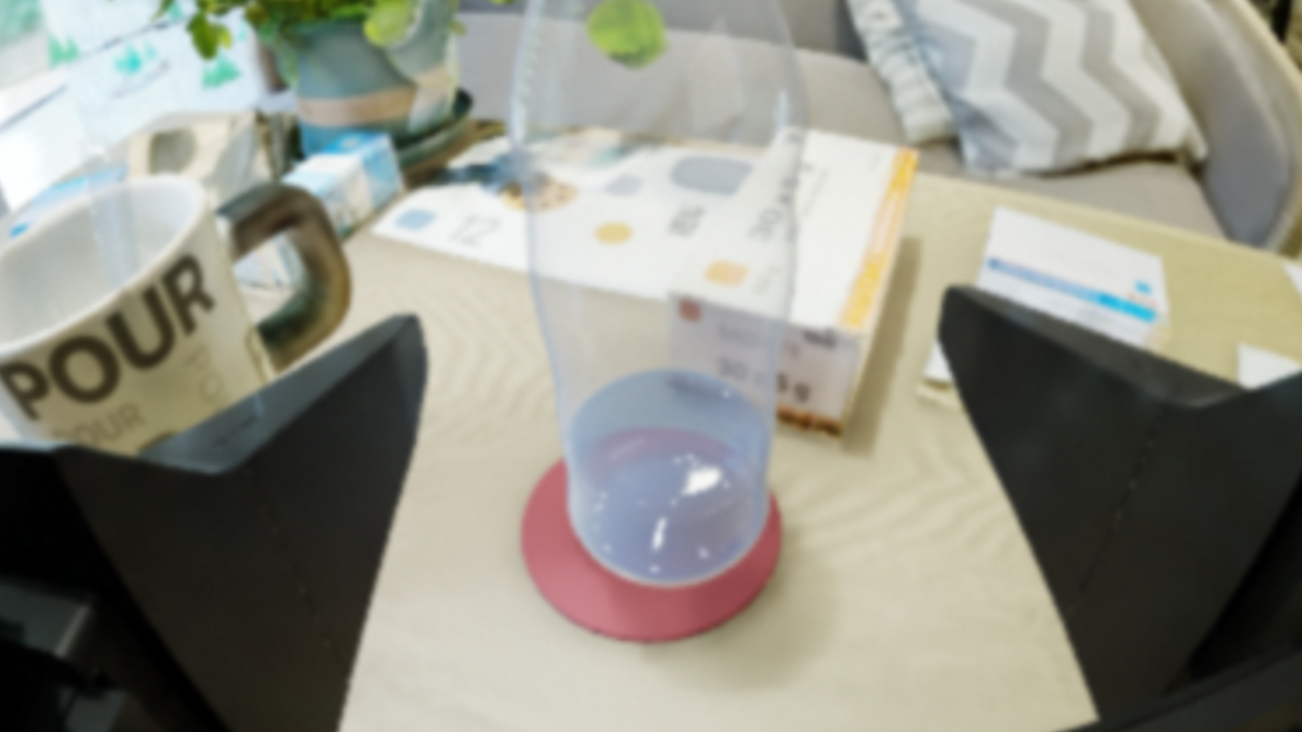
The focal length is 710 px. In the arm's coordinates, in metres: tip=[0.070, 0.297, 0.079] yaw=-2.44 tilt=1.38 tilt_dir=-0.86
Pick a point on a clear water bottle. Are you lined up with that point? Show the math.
Clear water bottle: at (656, 344)
Going straight down, the gripper lands at: (680, 670)
Gap right in the image ≈ -0.005 m
Gap up in the image ≈ 0.025 m
Image right, in the arm's axes = (cos(yaw), sin(yaw)) = (cos(-2.44), sin(-2.44)) = (-0.764, -0.645)
Image up, in the arm's axes = (-sin(yaw), cos(yaw)) = (0.645, -0.764)
Move = gap right × image right + gap up × image up = -0.005 × (-0.764, -0.645) + 0.025 × (0.645, -0.764) = (0.020, -0.016) m
New position = tip + move = (0.070, 0.297) + (0.020, -0.016) = (0.090, 0.281) m
Length of the move = √(0.020² + (-0.016)²) = 0.026 m
Lined up (within 0.02 m)? 0.026 ≥ 0.02, so no
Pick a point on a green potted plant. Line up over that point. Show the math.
Green potted plant: at (386, 26)
Going straight down, the gripper lands at: (680, 670)
Gap right in the image ≈ -0.147 m
Gap up in the image ≈ 0.333 m
Image right, in the arm's axes = (cos(yaw), sin(yaw)) = (cos(-2.44), sin(-2.44)) = (-0.764, -0.645)
Image up, in the arm's axes = (-sin(yaw), cos(yaw)) = (0.645, -0.764)
Move = gap right × image right + gap up × image up = -0.147 × (-0.764, -0.645) + 0.333 × (0.645, -0.764) = (0.327, -0.160) m
New position = tip + move = (0.070, 0.297) + (0.327, -0.160) = (0.397, 0.137) m
Length of the move = √(0.327² + (-0.160)²) = 0.364 m
Lined up before moving (within 0.02 m)? 0.364 ≥ 0.02, so no
